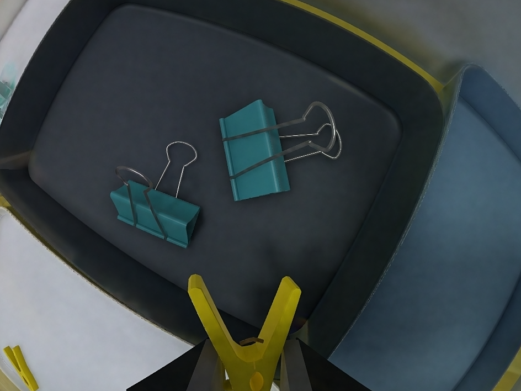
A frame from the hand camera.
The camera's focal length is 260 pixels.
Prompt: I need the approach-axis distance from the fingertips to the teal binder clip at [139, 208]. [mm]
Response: 50

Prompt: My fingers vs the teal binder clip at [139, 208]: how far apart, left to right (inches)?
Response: left by 2.5

